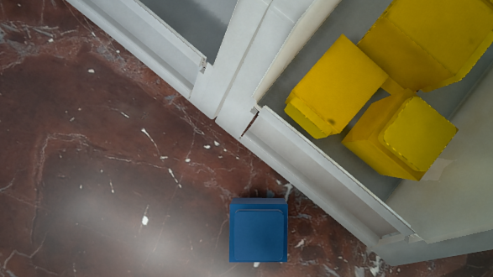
Estimate the yellow toy brick located at x=324, y=115's real width, not how big it looks in the image. Report lengths in centimeters.
3.1 centimeters.
Looking at the picture, what's the actual width of the blue toy brick located at x=255, y=241? Report lengths in centimeters.
3.2 centimeters.
What's your best estimate of how long the yellow toy brick located at x=324, y=115 is? Report lengths in centimeters.
4.8 centimeters.
